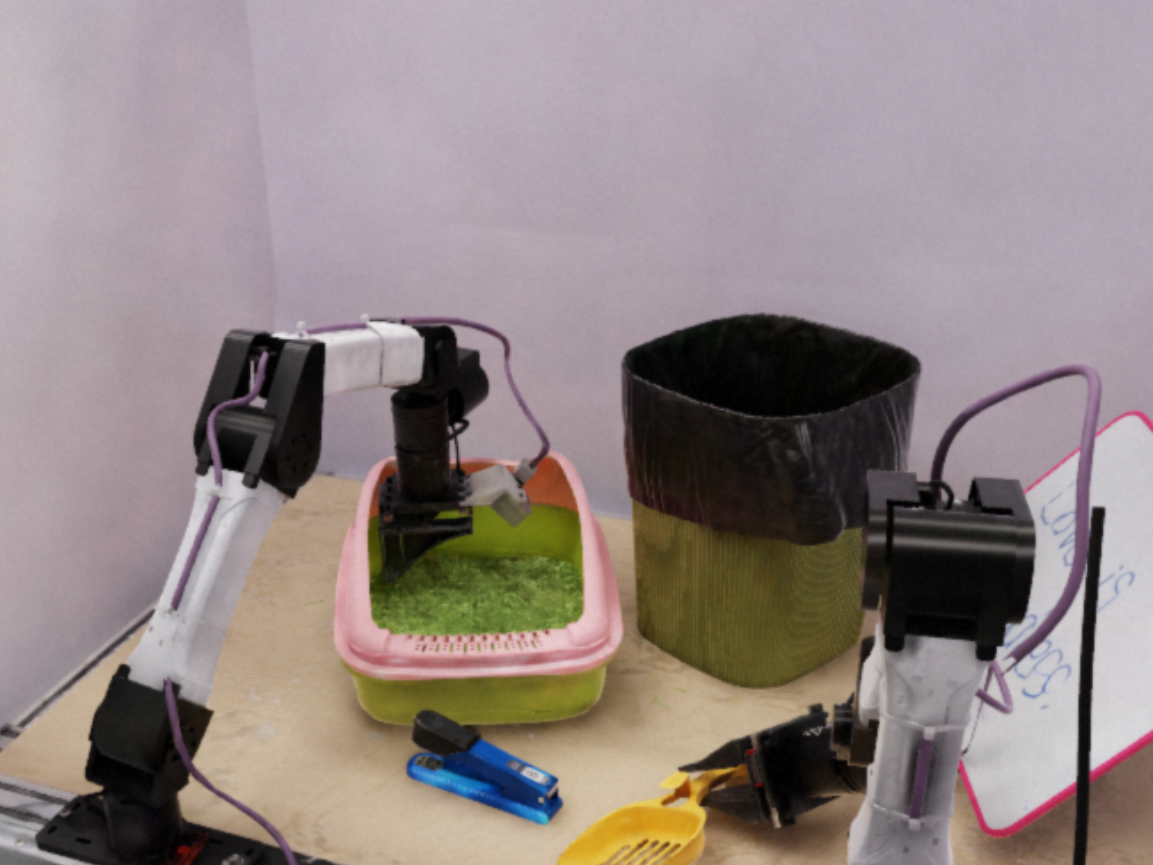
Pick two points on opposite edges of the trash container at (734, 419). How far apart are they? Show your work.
Real size ≈ 27.0 cm
Endpoints: (622, 401), (909, 449)
Size in the image = √((909 - 622)² + (449 - 401)²) = 291 px
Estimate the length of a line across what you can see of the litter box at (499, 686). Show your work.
Real size ≈ 23.8 cm
Endpoints: (357, 693), (603, 682)
Size in the image = √((603 - 357)² + (693 - 682)²) = 246 px
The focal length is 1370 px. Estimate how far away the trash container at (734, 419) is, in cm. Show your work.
Depth = focal length · real size / size in the image = 1370 · 27.0 / 291 = 127.1 cm
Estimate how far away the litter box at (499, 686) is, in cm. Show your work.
Depth = focal length · real size / size in the image = 1370 · 23.8 / 246 = 132.5 cm
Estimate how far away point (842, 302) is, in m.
1.524
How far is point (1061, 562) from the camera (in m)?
1.282
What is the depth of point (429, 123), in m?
1.616
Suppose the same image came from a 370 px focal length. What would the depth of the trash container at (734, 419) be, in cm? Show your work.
Depth = focal length · real size / size in the image = 370 · 27.0 / 291 = 34.3 cm
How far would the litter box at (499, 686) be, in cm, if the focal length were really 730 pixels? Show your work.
Depth = focal length · real size / size in the image = 730 · 23.8 / 246 = 70.6 cm
